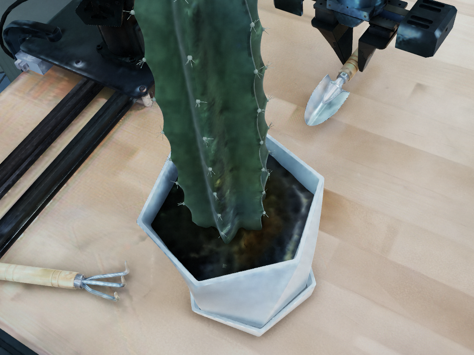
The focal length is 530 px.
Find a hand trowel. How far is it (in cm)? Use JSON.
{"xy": [325, 107], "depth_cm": 60.5}
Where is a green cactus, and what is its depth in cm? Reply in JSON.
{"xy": [214, 73], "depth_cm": 27.4}
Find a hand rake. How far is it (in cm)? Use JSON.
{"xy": [31, 276], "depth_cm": 53.5}
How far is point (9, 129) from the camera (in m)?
0.679
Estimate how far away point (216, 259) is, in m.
0.408
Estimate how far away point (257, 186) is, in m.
0.362
